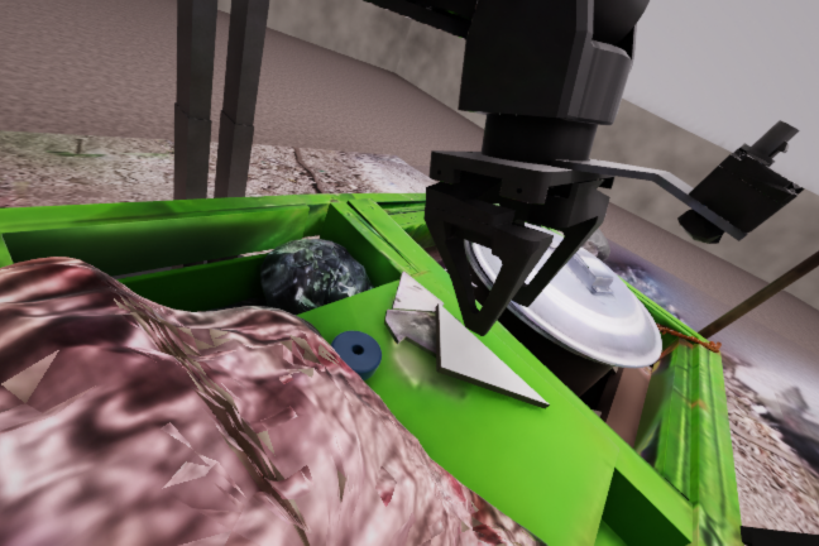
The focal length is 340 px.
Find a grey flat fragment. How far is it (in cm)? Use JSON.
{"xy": [411, 329], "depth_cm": 24.9}
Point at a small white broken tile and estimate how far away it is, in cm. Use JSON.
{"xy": [415, 296], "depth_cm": 27.9}
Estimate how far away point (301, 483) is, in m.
0.08
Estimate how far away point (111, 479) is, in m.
0.07
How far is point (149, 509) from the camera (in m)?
0.07
